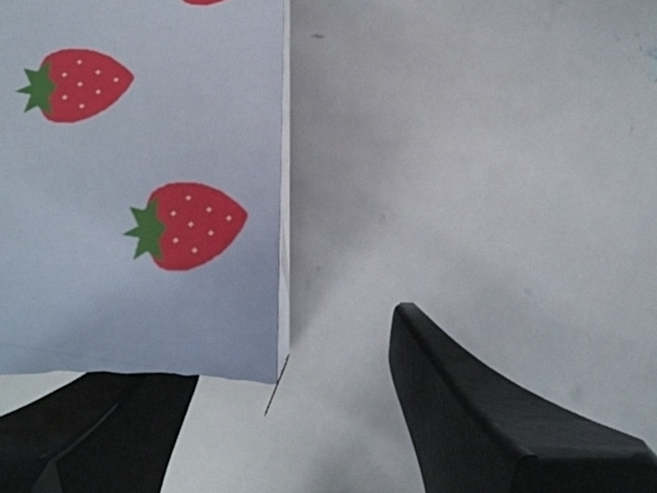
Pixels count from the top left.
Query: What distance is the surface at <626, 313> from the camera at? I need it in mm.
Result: ~215 millimetres
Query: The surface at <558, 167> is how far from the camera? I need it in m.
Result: ~0.228 metres
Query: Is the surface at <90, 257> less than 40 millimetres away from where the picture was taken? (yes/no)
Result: No
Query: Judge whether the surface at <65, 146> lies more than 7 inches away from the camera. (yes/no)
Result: No
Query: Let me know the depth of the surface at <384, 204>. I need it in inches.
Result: ~8.5 inches
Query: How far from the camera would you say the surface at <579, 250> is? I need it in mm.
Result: ~219 millimetres
